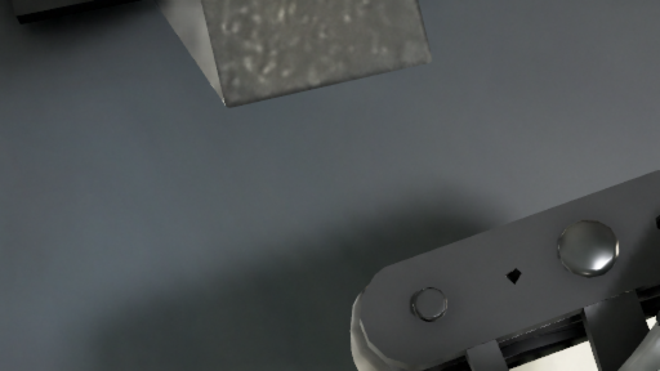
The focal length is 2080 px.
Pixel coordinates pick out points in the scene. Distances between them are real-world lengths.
Query: How far from point (231,331) is point (114,211)?
Result: 5.6 cm
Query: what depth is point (4,262) at
Result: 69.3 cm
Query: Tell me how far into the scene point (102,148) sits, measured from the camera.
Result: 69.9 cm
Query: From the camera, how far is point (114,211)?
Result: 69.7 cm
Query: How far is point (600,269) from point (102,148)?
Result: 23.9 cm
Query: Point (306,196) and point (4,262): distance?
Result: 10.3 cm
Query: depth from camera for point (514,119)
Result: 70.6 cm
Query: How far is point (600,269) from where the picture was taken?
Result: 51.0 cm
